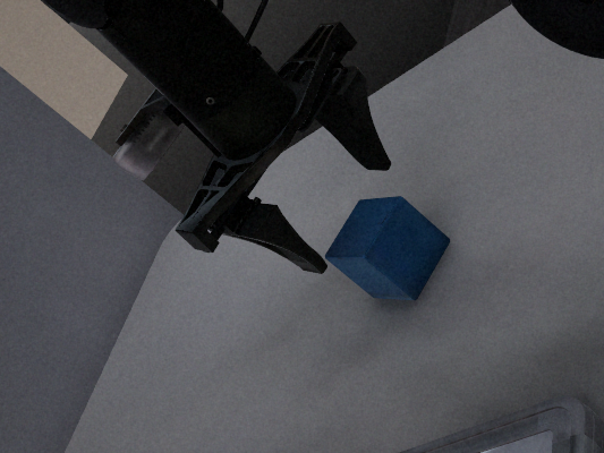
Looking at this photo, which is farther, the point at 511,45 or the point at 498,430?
the point at 511,45

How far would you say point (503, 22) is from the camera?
0.840m

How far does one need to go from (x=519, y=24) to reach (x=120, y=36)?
37.9cm

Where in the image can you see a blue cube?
(377, 254)

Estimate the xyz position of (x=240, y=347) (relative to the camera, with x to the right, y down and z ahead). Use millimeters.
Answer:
(-48, 96, 819)

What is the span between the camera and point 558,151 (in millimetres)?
656

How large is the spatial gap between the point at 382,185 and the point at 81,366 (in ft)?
1.258

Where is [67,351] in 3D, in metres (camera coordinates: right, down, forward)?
(-0.230, 0.123, 1.010)

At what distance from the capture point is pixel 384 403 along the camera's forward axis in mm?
621

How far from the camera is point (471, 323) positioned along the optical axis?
1.991 feet

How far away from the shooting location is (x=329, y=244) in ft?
2.687

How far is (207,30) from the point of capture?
0.565m

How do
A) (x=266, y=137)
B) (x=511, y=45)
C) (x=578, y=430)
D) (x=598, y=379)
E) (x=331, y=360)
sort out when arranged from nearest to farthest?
(x=578, y=430)
(x=598, y=379)
(x=266, y=137)
(x=331, y=360)
(x=511, y=45)

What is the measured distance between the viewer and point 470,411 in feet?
1.824

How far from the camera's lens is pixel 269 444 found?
691mm

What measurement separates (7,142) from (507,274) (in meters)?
0.625

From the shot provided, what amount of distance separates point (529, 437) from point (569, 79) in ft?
0.989

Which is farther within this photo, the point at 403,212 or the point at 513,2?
the point at 403,212
